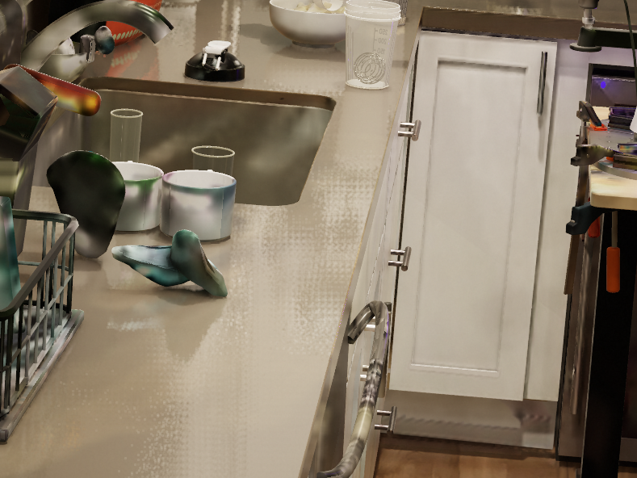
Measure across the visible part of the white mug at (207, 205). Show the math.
Actual span ≈ 8.6 cm
Edge pixels: (161, 204), (234, 206)
Apparent span = sqrt((234 - 161)^2 + (206 - 204)^2) = 73 px
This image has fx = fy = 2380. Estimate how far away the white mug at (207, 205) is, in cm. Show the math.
Depth = focal length * actual span / apparent span = 2380 * 8.6 / 73 = 280.4 cm
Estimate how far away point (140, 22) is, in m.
3.33
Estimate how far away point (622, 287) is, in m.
4.13
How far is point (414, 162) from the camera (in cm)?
473.8
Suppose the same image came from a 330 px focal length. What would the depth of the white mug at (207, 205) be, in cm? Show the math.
Depth = focal length * actual span / apparent span = 330 * 8.6 / 73 = 38.9 cm
